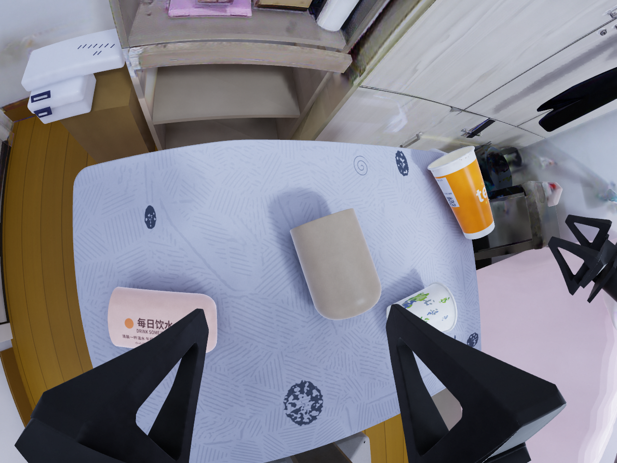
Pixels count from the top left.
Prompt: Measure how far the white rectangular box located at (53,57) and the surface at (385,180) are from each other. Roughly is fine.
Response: around 33 inches

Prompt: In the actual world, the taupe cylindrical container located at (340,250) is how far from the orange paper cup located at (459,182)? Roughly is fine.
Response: around 9 inches

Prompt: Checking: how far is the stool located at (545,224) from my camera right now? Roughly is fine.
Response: around 29 inches

